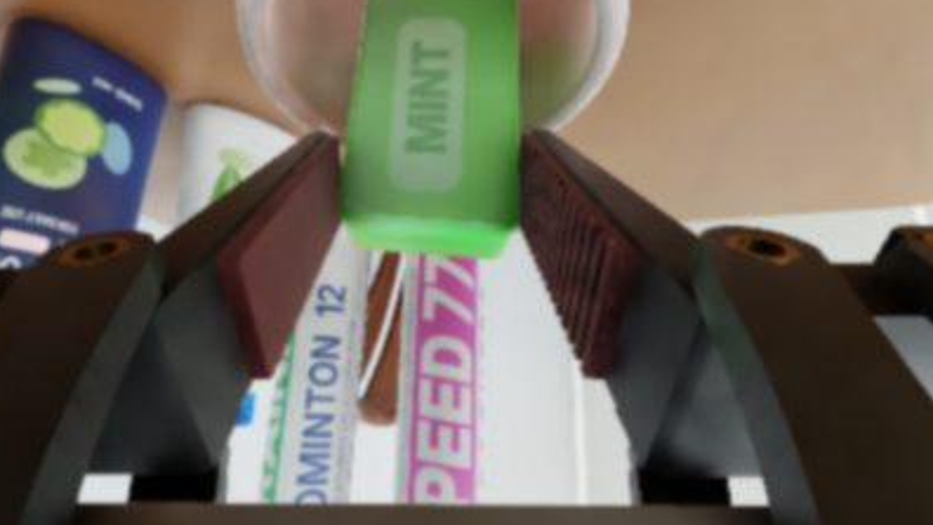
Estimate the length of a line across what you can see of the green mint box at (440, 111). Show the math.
Physical span ~ 4.5 cm
Endpoints: (351, 111), (517, 111)
Span in pixels = 517 - 351 = 166 px
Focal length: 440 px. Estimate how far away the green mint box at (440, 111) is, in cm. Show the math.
Distance from the camera = focal length * physical span / span in pixels = 440 * 4.5 / 166 = 11.9 cm
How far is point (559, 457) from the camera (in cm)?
126.9
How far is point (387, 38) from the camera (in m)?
0.126
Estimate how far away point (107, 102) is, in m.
0.241
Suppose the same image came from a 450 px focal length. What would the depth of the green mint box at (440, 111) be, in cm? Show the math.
Distance from the camera = focal length * physical span / span in pixels = 450 * 4.5 / 166 = 12.2 cm
